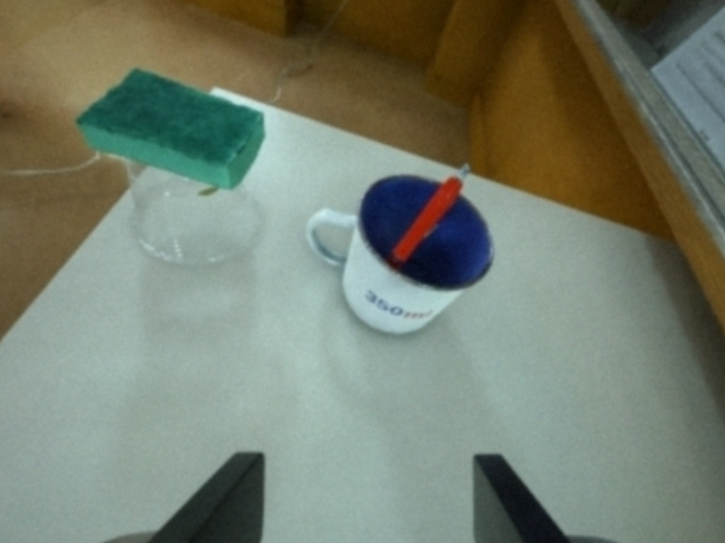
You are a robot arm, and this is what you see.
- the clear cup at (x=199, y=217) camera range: 236 mm
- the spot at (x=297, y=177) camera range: 336 mm
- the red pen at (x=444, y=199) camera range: 231 mm
